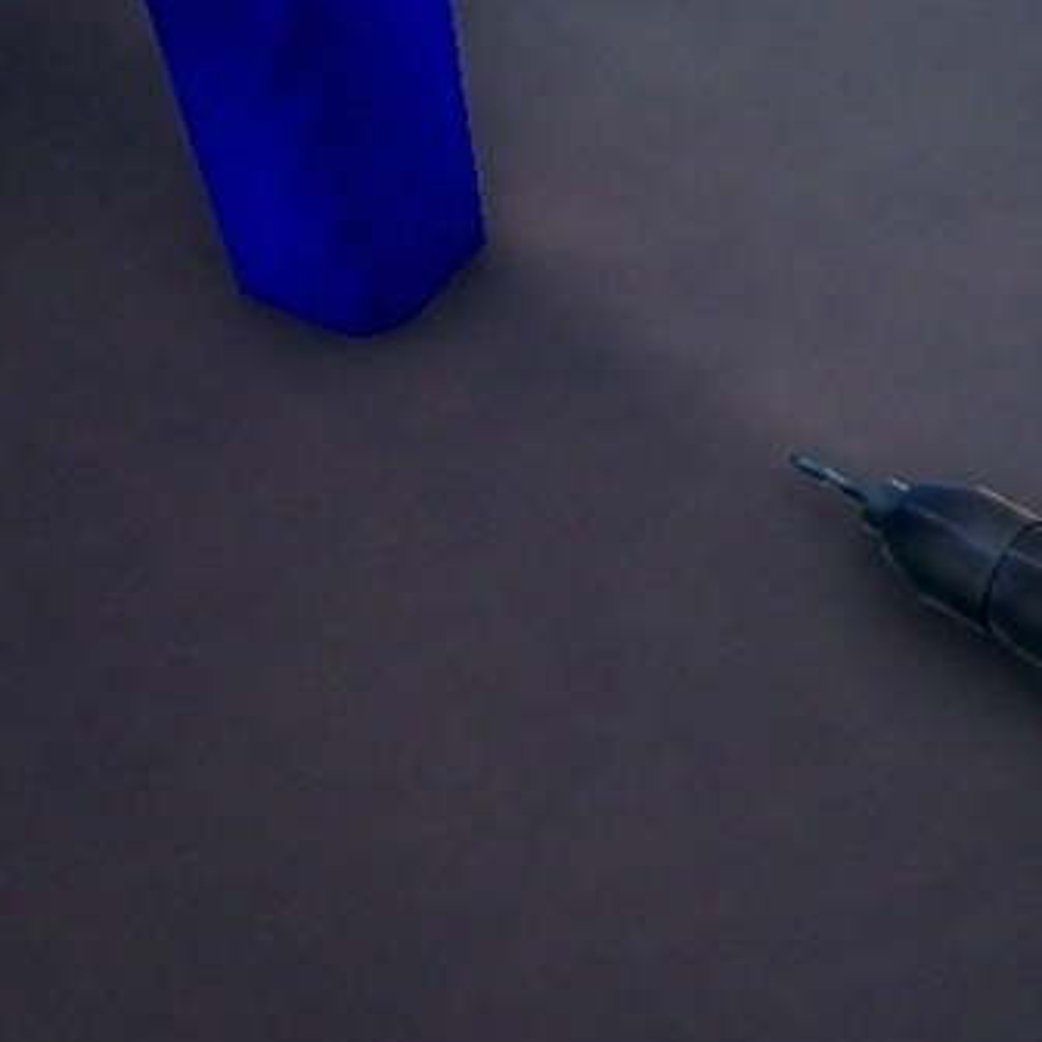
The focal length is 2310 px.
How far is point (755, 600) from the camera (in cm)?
51.2
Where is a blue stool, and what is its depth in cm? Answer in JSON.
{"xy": [370, 162], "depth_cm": 54.1}
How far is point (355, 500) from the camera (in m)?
0.54
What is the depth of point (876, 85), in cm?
62.0
